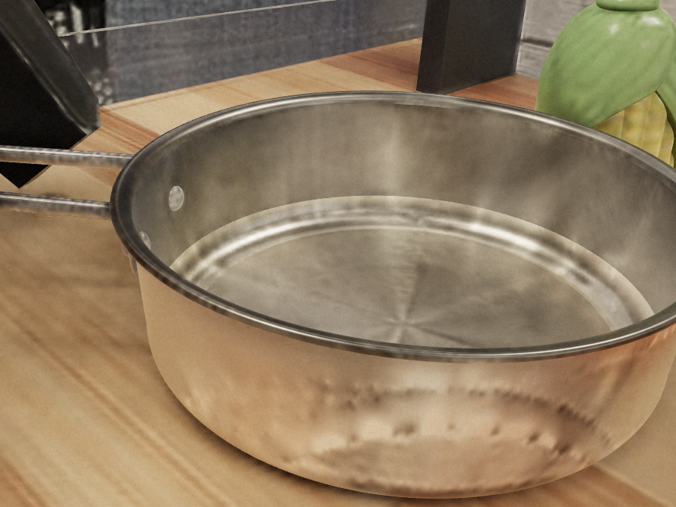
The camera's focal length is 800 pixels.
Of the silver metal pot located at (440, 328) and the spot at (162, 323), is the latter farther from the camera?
no

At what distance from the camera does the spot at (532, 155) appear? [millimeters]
The distance between the lens and the spot at (532, 155) is 166 mm.

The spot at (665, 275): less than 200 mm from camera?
yes

